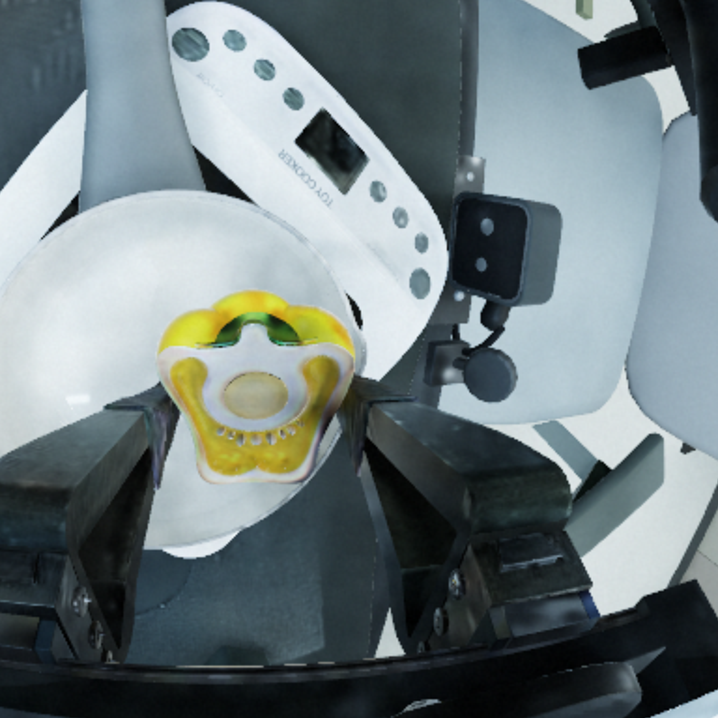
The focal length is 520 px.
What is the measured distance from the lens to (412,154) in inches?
8.73

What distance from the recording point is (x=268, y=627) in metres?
0.282

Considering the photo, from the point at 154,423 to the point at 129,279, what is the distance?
5.9 centimetres

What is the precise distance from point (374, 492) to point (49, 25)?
191mm

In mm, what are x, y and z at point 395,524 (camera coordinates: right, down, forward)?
(9, 38, 115)

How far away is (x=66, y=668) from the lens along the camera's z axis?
53 mm

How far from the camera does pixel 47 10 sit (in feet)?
0.438

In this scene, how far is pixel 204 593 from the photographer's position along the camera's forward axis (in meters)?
0.251

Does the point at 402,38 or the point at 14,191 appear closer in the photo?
the point at 14,191

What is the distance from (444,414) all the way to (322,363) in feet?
0.107

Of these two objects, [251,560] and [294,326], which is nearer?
[294,326]

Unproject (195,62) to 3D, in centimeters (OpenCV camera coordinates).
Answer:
(-4.7, -9.5, 14.1)

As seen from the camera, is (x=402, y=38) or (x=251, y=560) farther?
(x=251, y=560)

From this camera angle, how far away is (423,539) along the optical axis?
0.372 feet

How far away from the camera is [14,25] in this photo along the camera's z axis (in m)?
0.129

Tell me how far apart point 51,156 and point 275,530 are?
0.673ft

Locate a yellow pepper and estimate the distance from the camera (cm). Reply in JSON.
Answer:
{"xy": [285, 393], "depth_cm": 12.7}

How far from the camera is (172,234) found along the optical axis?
5.87 inches
